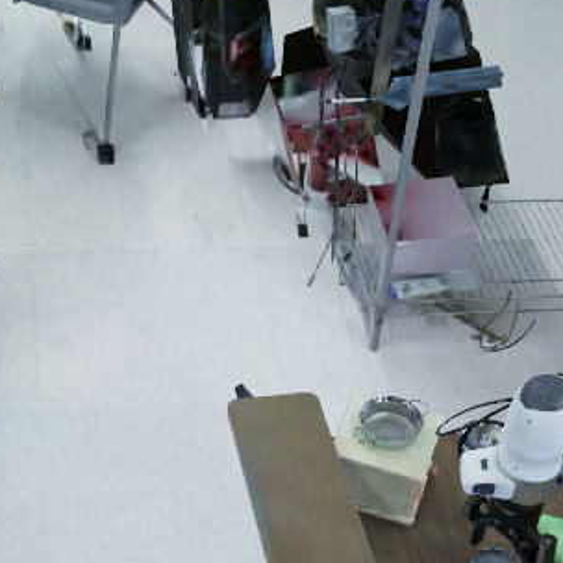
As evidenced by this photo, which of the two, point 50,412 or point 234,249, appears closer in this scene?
point 50,412

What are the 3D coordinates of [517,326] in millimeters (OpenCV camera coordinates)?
(638, 124, 3605)

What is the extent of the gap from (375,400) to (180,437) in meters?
1.161

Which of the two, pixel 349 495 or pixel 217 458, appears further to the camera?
pixel 217 458

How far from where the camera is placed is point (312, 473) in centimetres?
195.8

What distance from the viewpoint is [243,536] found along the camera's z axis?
2932mm

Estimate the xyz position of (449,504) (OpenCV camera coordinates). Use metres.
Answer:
(0.268, 0.356, 2.104)

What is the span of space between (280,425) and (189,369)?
133.9 centimetres

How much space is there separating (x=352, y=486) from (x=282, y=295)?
5.231 feet

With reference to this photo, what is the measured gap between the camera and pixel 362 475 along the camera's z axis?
2033mm

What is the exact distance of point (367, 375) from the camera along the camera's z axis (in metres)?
3.396

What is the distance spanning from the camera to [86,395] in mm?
3241

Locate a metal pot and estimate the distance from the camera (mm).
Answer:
[391,439], 2049 mm

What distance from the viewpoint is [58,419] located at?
316.7 cm

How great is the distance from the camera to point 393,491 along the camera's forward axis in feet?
6.670

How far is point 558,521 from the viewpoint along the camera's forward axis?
80.62 inches

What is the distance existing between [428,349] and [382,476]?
1.500 metres
